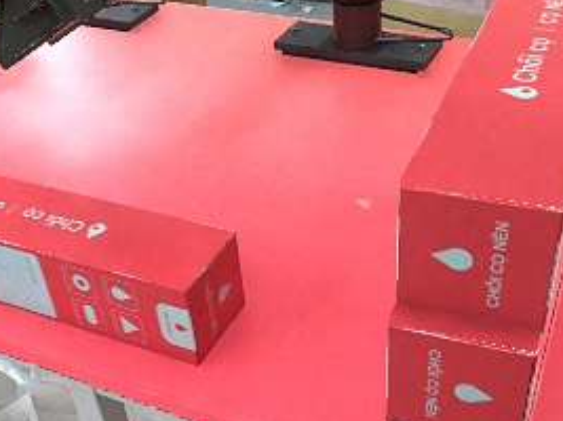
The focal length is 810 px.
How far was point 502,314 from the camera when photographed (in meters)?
0.424

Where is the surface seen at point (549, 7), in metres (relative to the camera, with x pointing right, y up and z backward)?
(0.181, 0.137, -0.568)

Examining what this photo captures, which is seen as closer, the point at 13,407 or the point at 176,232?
the point at 176,232

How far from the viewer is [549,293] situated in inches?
16.01

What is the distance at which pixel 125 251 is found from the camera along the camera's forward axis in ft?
2.099

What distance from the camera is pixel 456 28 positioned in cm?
121.0

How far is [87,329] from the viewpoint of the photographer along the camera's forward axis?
0.681 m

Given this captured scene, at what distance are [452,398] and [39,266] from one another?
36.5 centimetres

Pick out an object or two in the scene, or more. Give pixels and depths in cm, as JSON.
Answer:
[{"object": "long red box", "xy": [486, 154], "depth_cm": 42.1}]

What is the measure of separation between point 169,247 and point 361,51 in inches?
20.12

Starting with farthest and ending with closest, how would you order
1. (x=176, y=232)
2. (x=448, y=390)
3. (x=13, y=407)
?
(x=13, y=407) > (x=176, y=232) > (x=448, y=390)

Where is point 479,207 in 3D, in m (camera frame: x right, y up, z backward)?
(0.095, 0.001, -0.393)

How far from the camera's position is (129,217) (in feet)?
2.224

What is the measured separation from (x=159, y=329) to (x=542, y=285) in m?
0.328

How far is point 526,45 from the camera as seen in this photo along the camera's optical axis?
522mm

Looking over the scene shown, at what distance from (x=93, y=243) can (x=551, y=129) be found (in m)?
0.370

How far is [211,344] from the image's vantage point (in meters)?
0.649
